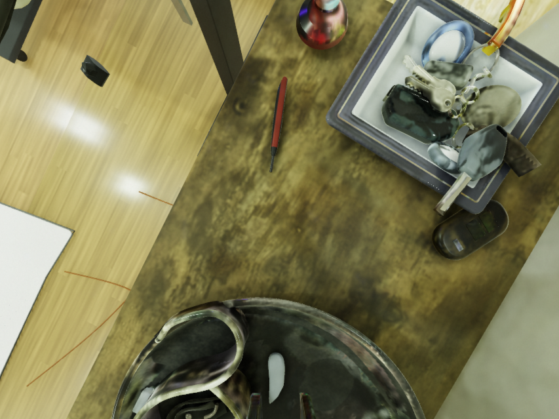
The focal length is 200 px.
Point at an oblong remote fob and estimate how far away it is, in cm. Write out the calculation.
Position in the image: (409, 102)
Edge pixels: (382, 99), (454, 134)
Size in the image = √((454 − 382)² + (134 − 99)²) = 80 px
True size ≈ 7.2 cm
Distance = focal length × true size / size in the image = 200 × 7.2 / 80 = 18.0 cm
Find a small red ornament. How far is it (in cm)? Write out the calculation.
Position in the image: (314, 29)
Edge pixels: (305, 0), (342, 37)
Size in the image = √((342 − 305)² + (37 − 0)²) = 52 px
True size ≈ 4.6 cm
Distance = focal length × true size / size in the image = 200 × 4.6 / 52 = 17.7 cm
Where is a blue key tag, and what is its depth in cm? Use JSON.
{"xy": [451, 44], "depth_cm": 17.8}
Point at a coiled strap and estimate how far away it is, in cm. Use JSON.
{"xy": [218, 414], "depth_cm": 20.0}
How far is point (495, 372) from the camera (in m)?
0.192
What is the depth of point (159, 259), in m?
0.215
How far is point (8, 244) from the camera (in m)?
0.983
